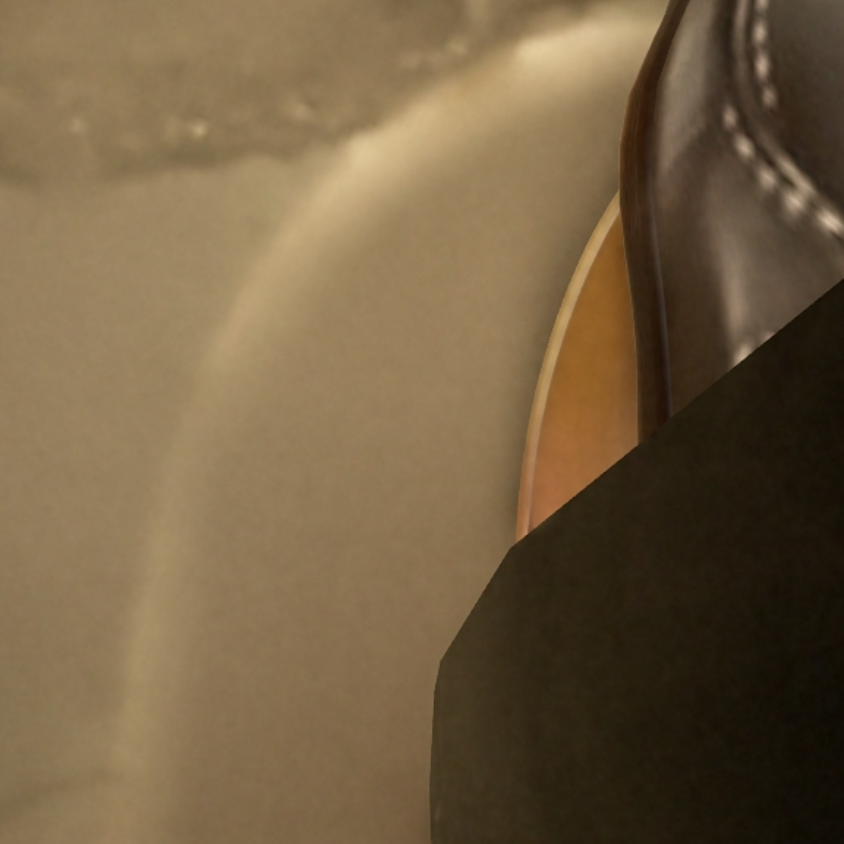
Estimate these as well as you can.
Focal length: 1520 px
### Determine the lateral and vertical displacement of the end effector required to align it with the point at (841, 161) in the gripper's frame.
0.102 m right / 0.023 m down

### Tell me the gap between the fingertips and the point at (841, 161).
0.194 m

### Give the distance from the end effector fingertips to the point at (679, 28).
0.227 m

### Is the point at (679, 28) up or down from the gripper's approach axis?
down

